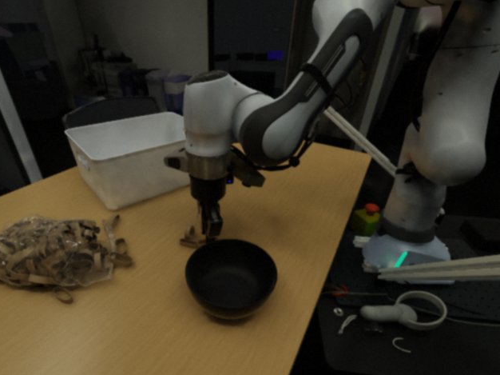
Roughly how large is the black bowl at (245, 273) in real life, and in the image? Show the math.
Real span ≈ 16.8 cm
Edge pixels: (186, 279), (277, 279)
Apparent span = 277 - 186 = 91 px
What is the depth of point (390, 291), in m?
0.71
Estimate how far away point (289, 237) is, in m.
0.69
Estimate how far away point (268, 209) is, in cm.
79.7
